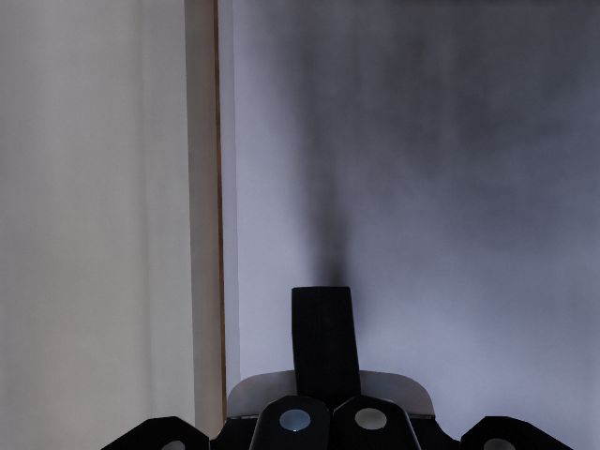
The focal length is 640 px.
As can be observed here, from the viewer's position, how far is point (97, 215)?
0.195m

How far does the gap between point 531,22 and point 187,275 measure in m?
0.112

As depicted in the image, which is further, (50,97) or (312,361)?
(50,97)

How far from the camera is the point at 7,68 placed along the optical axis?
21.6 centimetres

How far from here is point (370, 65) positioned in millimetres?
142

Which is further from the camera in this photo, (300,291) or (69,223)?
(69,223)

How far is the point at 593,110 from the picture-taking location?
0.387ft

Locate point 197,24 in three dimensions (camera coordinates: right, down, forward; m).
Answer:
(-0.030, -0.058, 0.184)

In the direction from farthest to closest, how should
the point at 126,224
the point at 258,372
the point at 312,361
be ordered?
the point at 126,224
the point at 258,372
the point at 312,361

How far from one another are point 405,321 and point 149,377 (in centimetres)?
8.5

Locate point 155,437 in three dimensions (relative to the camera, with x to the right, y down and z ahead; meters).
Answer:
(-0.021, 0.031, 0.093)

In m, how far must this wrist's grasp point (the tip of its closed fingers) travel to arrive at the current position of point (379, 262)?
0.019

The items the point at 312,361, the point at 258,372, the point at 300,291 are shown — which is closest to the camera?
the point at 312,361

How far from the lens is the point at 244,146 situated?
163 mm

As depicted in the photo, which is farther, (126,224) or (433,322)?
(126,224)

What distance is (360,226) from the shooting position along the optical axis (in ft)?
0.479

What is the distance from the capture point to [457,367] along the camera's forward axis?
13.5 centimetres

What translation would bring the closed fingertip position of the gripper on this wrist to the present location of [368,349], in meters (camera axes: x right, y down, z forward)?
(0.011, 0.007, 0.005)

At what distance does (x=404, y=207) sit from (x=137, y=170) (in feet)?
0.276

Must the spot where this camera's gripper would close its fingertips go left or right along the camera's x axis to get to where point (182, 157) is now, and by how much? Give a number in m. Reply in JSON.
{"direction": "left", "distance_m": 0.039}

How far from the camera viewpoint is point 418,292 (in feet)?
0.457

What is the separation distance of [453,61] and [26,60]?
146 millimetres

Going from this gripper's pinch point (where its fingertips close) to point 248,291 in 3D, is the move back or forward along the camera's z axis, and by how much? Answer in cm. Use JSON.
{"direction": "forward", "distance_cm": 2.4}

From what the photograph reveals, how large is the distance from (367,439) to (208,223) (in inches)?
4.33

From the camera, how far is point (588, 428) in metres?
0.122

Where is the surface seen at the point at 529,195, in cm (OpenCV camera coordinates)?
(4.5, -0.6, 12.5)

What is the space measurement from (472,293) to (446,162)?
0.092ft
